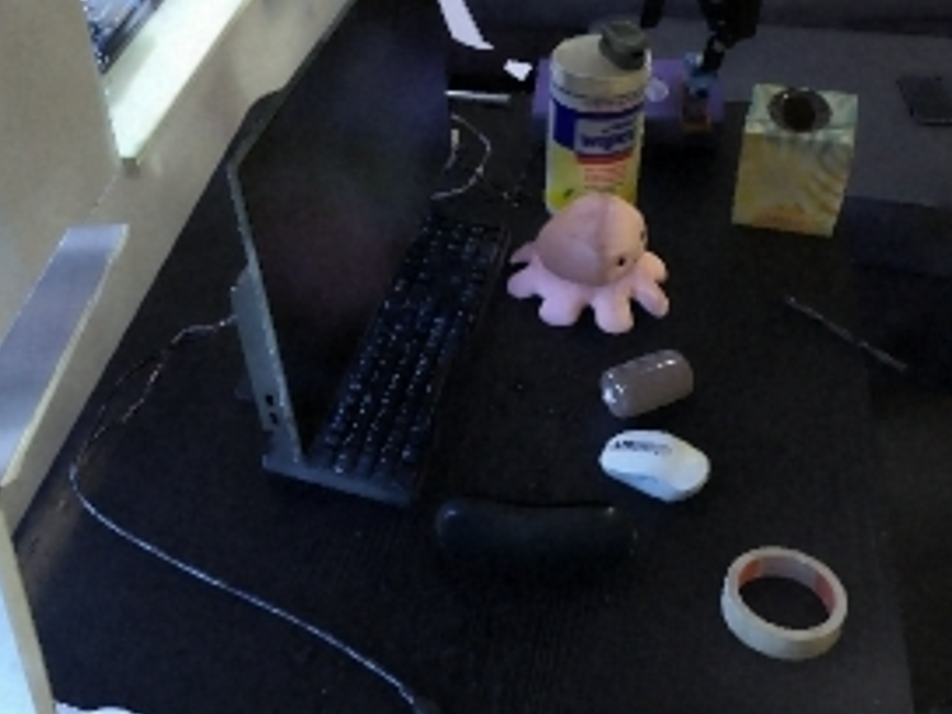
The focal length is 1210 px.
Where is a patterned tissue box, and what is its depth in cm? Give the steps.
Location: (775, 159)
Edges: (785, 230), (805, 88)
Apparent size = √((805 − 785)² + (230 − 88)²) = 143 px
Real size ≈ 16.9 cm
Distance = focal length × real size ÷ apparent size = 1210 × 16.9 ÷ 143 = 143.0 cm
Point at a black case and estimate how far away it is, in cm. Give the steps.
Location: (516, 540)
Edges: (438, 530), (632, 542)
Apparent size = √((632 − 438)² + (542 − 530)²) = 194 px
Real size ≈ 16.1 cm
Distance = focal length × real size ÷ apparent size = 1210 × 16.1 ÷ 194 = 100.4 cm
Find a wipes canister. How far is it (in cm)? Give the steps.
Location: (607, 159)
Edges: (550, 124), (643, 128)
Apparent size = √((643 − 550)² + (128 − 124)²) = 93 px
Real size ≈ 10.5 cm
Distance = focal length × real size ÷ apparent size = 1210 × 10.5 ÷ 93 = 136.6 cm
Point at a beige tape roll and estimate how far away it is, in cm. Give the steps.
Location: (817, 575)
Edges: (721, 602), (846, 602)
Apparent size = 846 − 721 = 125 px
Real size ≈ 9.9 cm
Distance = focal length × real size ÷ apparent size = 1210 × 9.9 ÷ 125 = 95.8 cm
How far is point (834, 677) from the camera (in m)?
0.970
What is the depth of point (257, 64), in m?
2.104
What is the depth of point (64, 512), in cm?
119.0
